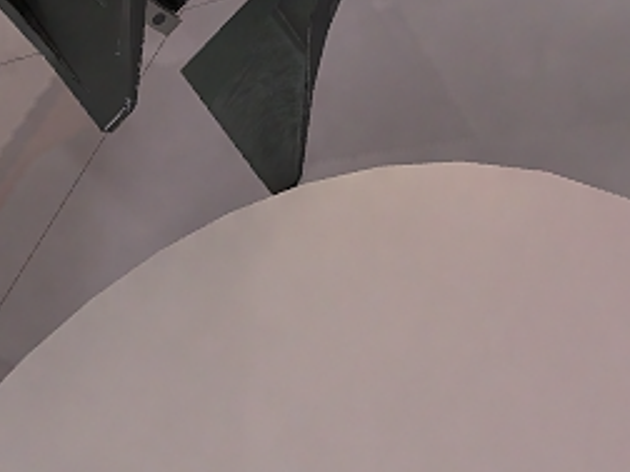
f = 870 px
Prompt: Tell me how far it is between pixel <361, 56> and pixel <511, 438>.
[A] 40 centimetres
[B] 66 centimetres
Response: A

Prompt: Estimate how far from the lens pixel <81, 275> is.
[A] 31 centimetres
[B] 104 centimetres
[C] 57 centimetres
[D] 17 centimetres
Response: C

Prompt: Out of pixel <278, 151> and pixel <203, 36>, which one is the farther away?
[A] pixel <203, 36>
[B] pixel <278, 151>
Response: A

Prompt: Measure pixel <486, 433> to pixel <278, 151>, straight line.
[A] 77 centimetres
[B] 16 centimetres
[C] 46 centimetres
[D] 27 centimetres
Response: B

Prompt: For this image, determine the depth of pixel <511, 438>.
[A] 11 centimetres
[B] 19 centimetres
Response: B

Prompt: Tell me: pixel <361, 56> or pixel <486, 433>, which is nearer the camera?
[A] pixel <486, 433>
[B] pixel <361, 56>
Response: A

